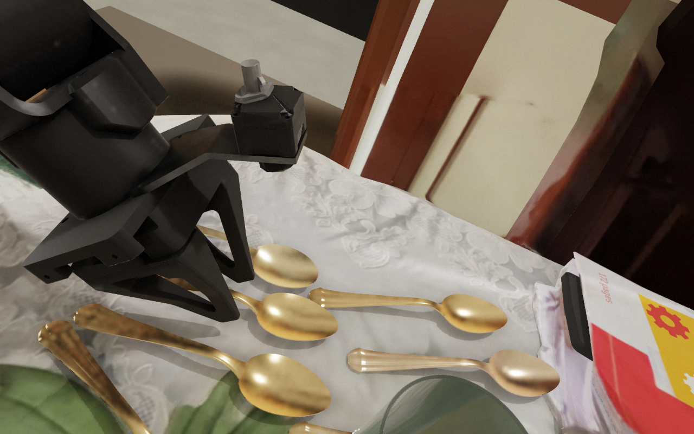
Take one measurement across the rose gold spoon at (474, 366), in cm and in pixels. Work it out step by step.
Real span ≈ 15.4 cm
Opposite edges: (354, 349), (560, 379)
Span in pixels = √((560 − 354)² + (379 − 349)²) = 208 px
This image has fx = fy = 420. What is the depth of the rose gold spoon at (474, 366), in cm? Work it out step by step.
Distance = focal length × real span ÷ span in pixels = 420 × 15.4 ÷ 208 = 31.1 cm
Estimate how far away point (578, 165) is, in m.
0.385
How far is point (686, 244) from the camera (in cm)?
44.1
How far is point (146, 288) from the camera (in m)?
0.229
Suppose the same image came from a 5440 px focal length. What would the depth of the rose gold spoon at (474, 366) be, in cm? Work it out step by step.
Distance = focal length × real span ÷ span in pixels = 5440 × 15.4 ÷ 208 = 402.8 cm
